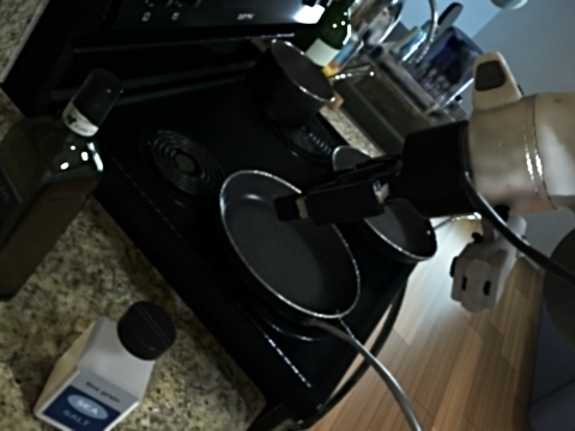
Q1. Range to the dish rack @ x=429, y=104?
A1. The depth of the dish rack @ x=429, y=104 is 2414 mm.

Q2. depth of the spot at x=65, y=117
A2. Measured from the camera, the spot at x=65, y=117 is 544 mm away.

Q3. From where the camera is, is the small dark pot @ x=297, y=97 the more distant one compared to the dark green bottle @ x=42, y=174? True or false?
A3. true

